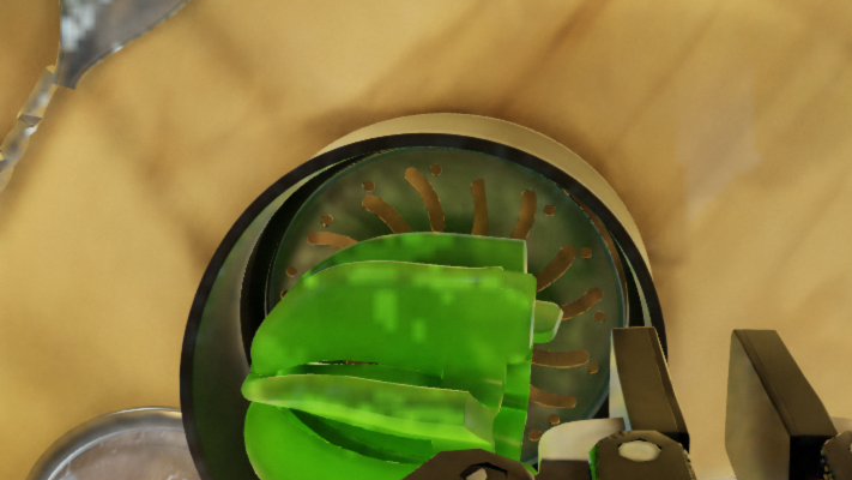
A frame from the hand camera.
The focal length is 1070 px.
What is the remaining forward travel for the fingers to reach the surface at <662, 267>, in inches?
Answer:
1.6
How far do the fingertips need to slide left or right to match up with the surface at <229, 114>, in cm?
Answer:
left by 8.3
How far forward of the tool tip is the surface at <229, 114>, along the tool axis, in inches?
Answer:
1.8
